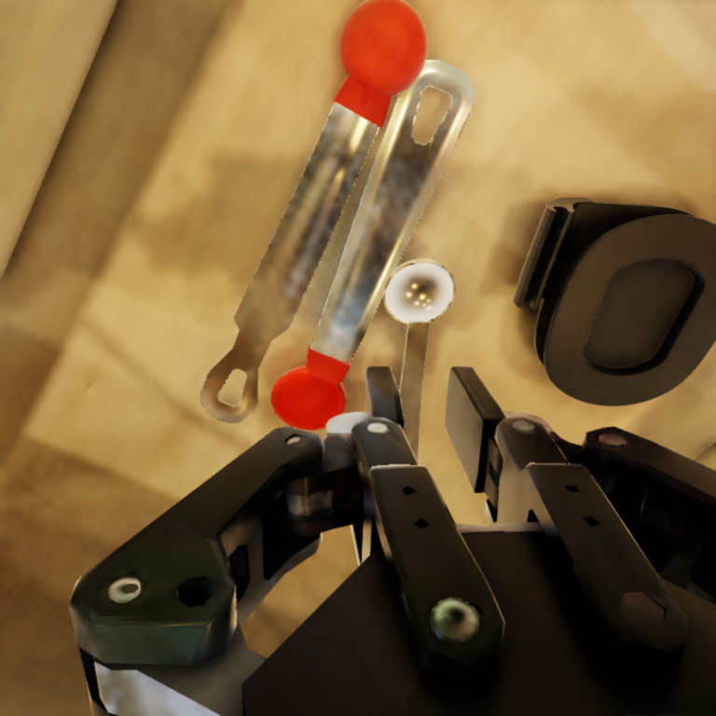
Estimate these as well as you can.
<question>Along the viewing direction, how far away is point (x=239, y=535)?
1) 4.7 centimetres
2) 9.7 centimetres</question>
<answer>2) 9.7 centimetres</answer>
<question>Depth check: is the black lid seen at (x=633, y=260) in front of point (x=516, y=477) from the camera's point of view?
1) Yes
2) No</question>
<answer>2) No</answer>
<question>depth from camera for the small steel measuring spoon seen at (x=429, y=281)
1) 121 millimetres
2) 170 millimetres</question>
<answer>2) 170 millimetres</answer>
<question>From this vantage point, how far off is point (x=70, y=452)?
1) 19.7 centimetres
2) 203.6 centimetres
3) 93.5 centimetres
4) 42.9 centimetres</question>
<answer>1) 19.7 centimetres</answer>
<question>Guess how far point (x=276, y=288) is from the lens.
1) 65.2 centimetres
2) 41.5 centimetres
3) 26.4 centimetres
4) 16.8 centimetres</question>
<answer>4) 16.8 centimetres</answer>
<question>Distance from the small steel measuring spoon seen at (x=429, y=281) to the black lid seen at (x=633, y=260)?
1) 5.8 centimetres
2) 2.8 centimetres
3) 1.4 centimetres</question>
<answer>1) 5.8 centimetres</answer>
